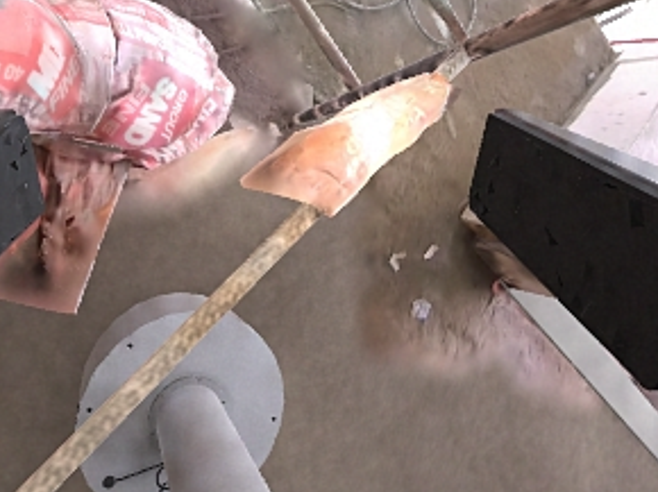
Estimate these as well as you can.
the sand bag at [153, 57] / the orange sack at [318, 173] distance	18 inches
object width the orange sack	5 inches
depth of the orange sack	25 inches
